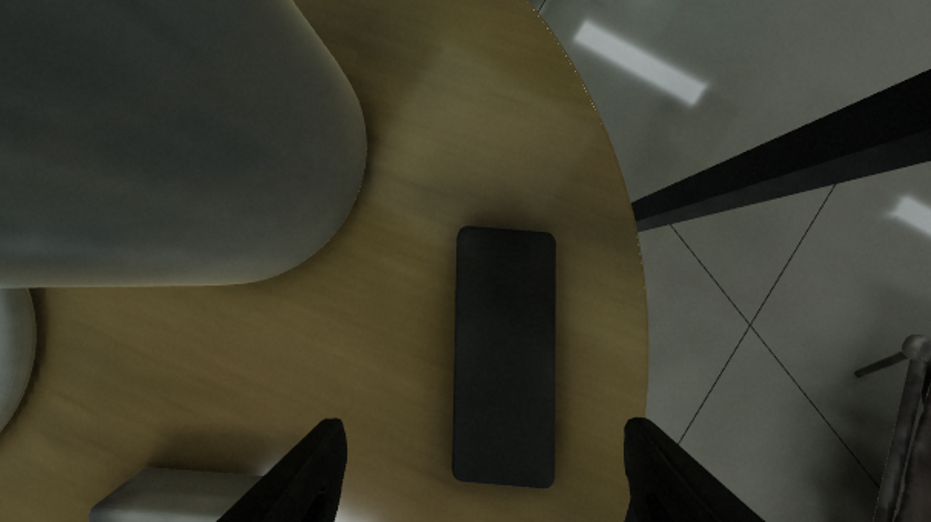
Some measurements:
The black slim box is approximately 2 inches in width.
At full length, the black slim box measures close to 5 inches.
The camera sees the black slim box at a depth of 7 inches.
